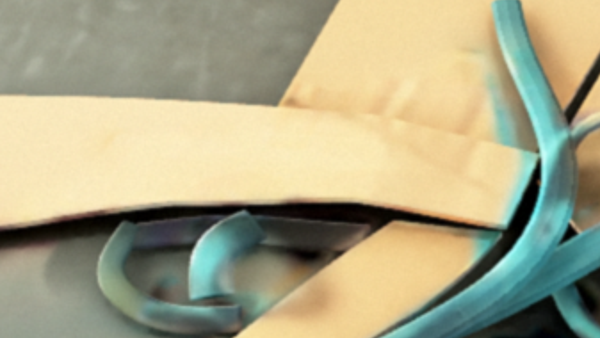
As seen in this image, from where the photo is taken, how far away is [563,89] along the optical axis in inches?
14.65

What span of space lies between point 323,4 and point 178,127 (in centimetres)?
6.5

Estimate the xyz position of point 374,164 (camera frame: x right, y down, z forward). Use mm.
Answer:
(18, -1, 356)

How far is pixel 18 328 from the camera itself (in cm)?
36.2

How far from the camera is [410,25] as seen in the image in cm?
39.2

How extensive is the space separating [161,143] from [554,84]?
0.337 feet

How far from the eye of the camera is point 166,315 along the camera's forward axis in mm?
350

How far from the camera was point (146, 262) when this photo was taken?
0.368 metres

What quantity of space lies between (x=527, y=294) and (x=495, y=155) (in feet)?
0.130

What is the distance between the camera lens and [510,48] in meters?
0.372

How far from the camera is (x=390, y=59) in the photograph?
0.386 meters

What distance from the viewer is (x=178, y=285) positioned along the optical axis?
363 millimetres

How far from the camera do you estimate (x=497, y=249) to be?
14.00 inches

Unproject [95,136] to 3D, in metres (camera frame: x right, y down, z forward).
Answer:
(-0.053, -0.009, 0.377)

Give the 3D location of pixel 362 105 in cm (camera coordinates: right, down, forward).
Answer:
(1.6, -1.7, 37.8)
